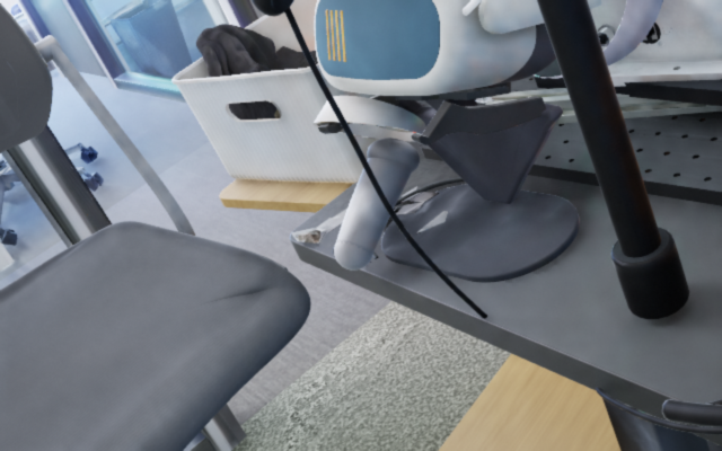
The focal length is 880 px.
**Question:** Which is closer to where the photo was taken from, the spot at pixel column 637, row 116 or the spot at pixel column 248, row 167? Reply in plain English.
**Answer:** From the camera's viewpoint, the closer of the spot at pixel column 637, row 116 and the spot at pixel column 248, row 167 is the spot at pixel column 637, row 116.

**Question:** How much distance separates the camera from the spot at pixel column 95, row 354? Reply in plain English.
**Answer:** From where the picture was taken, the spot at pixel column 95, row 354 is about 82.0 centimeters away.

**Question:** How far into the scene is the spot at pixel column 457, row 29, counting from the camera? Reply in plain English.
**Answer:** Seen from the camera, the spot at pixel column 457, row 29 lies at a depth of 57.5 centimeters.

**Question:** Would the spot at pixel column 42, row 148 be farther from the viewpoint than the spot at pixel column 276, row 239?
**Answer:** no

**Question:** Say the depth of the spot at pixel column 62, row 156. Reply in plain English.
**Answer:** The spot at pixel column 62, row 156 is at a depth of 153.6 centimeters.

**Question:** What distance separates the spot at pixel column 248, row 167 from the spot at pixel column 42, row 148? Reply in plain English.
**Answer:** The Euclidean distance from the spot at pixel column 248, row 167 to the spot at pixel column 42, row 148 measures 53.0 centimeters.

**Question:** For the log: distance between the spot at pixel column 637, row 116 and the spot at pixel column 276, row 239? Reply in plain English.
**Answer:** Going straight from the spot at pixel column 637, row 116 to the spot at pixel column 276, row 239 covers 188.9 centimeters.

